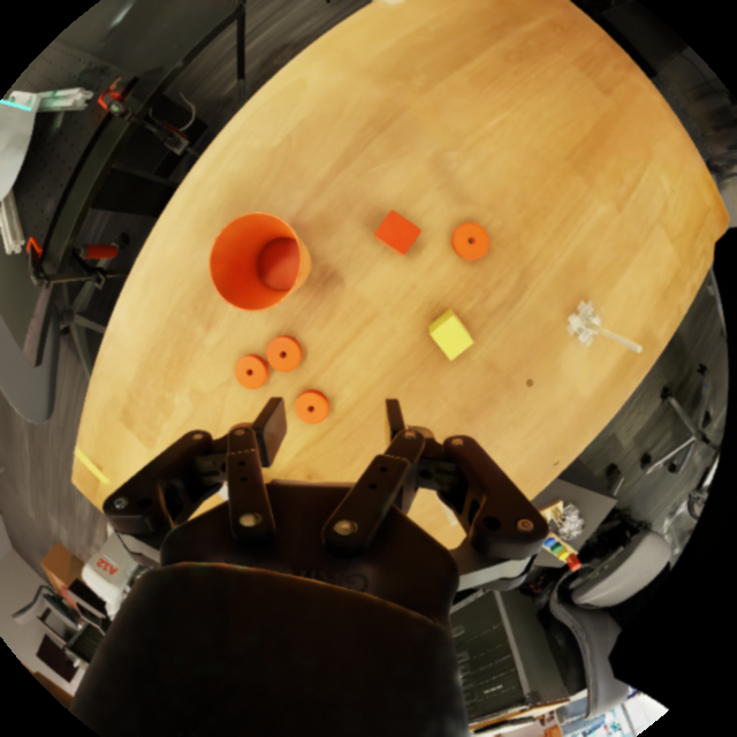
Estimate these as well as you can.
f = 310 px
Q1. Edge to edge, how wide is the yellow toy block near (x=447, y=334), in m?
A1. 0.029 metres

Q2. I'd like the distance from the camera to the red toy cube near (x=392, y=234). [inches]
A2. 10.0 inches

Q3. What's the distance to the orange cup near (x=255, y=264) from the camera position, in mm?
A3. 285 millimetres

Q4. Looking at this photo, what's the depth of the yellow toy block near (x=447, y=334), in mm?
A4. 283 millimetres

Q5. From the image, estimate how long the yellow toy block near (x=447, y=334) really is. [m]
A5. 0.041 metres

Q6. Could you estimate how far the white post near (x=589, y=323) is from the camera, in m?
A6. 0.292 metres

